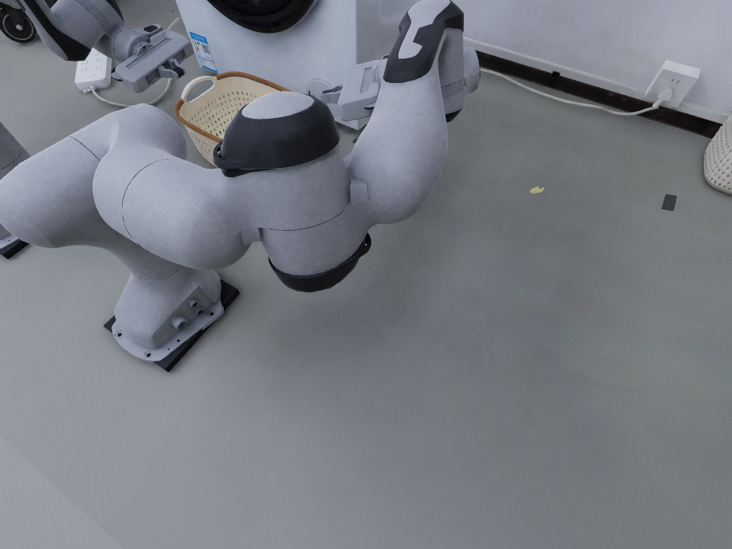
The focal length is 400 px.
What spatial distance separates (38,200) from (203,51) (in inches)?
36.85

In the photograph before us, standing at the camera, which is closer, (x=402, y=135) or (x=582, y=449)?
(x=402, y=135)

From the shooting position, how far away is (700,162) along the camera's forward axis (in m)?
1.08

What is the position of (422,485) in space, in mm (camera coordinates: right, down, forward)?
(94, 346, 651)

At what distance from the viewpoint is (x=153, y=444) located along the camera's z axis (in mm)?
680

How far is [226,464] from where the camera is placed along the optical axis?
0.67 m

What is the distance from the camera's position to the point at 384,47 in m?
1.02

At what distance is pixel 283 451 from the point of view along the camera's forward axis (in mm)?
677

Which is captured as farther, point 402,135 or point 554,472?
point 554,472

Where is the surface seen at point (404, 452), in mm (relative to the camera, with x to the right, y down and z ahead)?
(67, 304, 678)

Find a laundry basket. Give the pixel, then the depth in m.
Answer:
(203,139), 0.940 m

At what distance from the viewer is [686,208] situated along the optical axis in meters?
0.99

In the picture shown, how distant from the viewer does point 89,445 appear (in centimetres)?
67.9

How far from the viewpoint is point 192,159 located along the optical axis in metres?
1.07

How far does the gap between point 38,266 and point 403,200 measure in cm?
89.8

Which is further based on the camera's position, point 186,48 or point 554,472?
point 186,48

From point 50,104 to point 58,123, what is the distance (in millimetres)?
111

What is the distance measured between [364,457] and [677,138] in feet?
4.04
